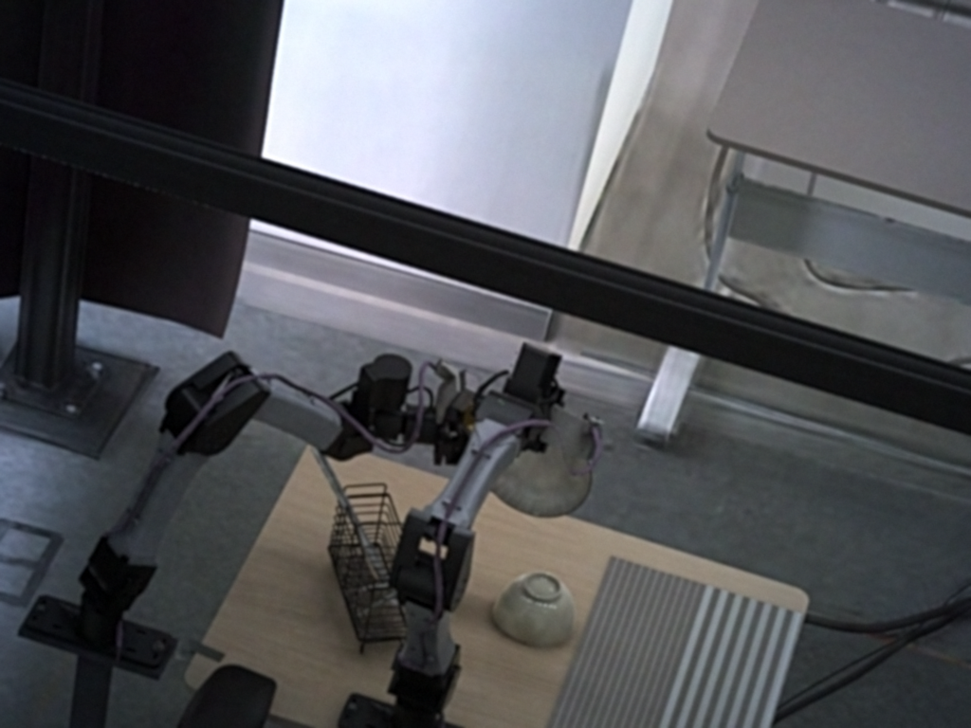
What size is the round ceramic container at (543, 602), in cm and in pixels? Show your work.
Physical size ≈ 11.6 cm
Opposite edges: (509, 583), (565, 640)
Size in the image = sqrt((565 - 509)^2 + (640 - 583)^2) = 80 px
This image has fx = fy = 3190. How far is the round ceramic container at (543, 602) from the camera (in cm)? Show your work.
Distance = focal length * physical size / size in the image = 3190 * 11.6 / 80 = 462.6 cm
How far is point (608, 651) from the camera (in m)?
4.61
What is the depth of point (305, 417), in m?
4.38
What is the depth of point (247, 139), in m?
5.50
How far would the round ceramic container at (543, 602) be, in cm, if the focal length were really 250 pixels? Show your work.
Distance = focal length * physical size / size in the image = 250 * 11.6 / 80 = 36.2 cm
